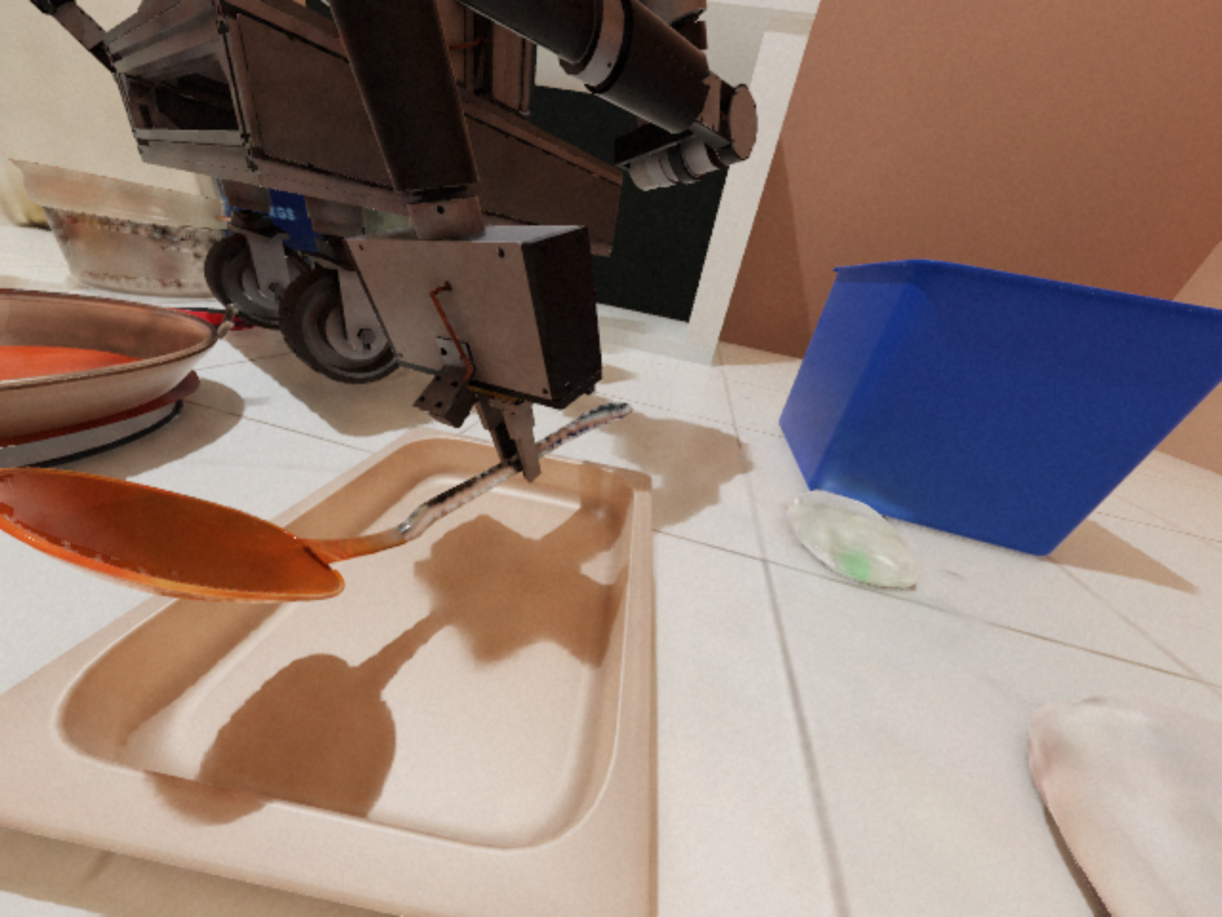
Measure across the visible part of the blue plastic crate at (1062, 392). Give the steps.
Physical size ~ 31.6 cm
Edge pixels: (976, 540), (1022, 275)
Size in the image = sqrt((1022 - 976)**2 + (540 - 275)**2) = 269 px
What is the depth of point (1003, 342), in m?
0.399
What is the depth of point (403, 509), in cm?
35.8
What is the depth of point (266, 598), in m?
0.130
